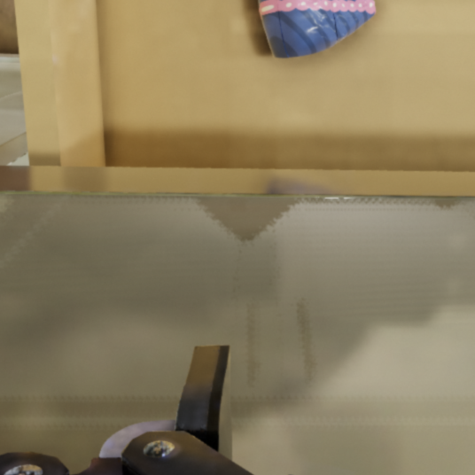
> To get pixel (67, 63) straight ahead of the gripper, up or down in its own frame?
up
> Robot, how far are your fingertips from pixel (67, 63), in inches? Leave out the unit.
8.6
